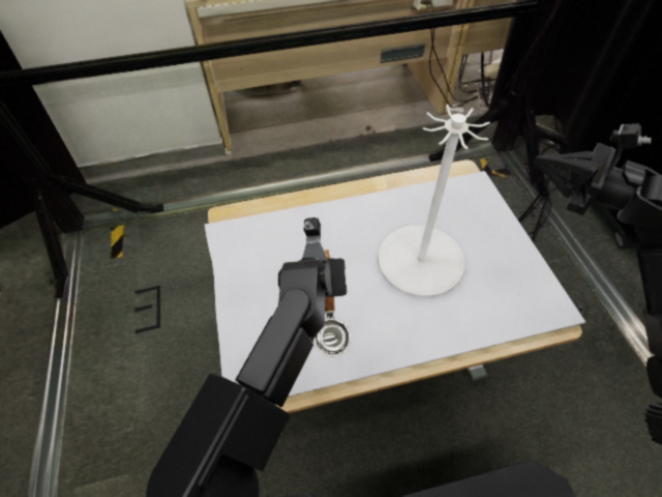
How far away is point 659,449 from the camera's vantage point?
4.529ft

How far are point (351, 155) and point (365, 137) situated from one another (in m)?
0.161

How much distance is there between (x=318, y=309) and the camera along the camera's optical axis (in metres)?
0.638

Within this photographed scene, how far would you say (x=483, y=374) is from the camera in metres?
1.505

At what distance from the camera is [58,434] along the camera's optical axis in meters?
1.422

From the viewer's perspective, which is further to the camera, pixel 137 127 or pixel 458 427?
pixel 137 127

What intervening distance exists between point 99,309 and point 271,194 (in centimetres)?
85.3

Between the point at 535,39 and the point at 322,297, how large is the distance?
161.2cm

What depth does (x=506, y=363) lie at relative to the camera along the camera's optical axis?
5.100 ft

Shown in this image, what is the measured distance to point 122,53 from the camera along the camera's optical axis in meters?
1.732

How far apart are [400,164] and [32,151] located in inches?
60.09

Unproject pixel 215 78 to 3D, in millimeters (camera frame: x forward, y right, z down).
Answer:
(1969, -514, -759)

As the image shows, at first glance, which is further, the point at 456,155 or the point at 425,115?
the point at 425,115

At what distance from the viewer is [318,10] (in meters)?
1.843

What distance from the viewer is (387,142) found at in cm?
226.4

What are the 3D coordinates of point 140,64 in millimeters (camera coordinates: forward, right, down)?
(1505, -651, -626)
